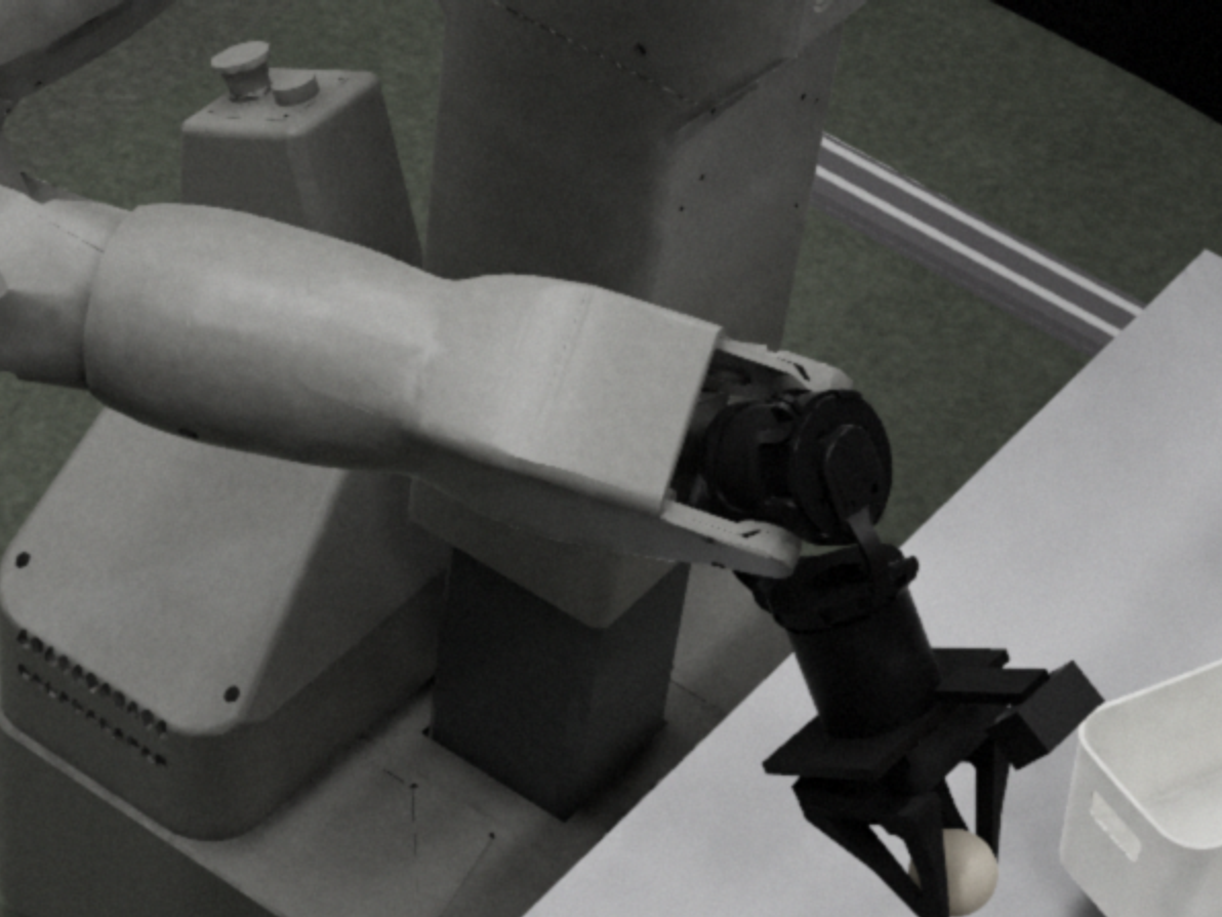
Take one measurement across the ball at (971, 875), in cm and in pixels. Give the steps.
Physical span ≈ 3.6 cm
Endpoints: (968, 831), (975, 912)
Span in the image = √((975 − 968)² + (912 − 831)²) = 81 px
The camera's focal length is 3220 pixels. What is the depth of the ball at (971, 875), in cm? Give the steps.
Depth = focal length × physical span / span in the image = 3220 × 3.6 / 81 = 143.1 cm
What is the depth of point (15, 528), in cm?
266.8
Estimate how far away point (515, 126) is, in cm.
177.6
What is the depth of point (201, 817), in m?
2.097
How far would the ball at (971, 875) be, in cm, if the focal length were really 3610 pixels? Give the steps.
Depth = focal length × physical span / span in the image = 3610 × 3.6 / 81 = 160.4 cm
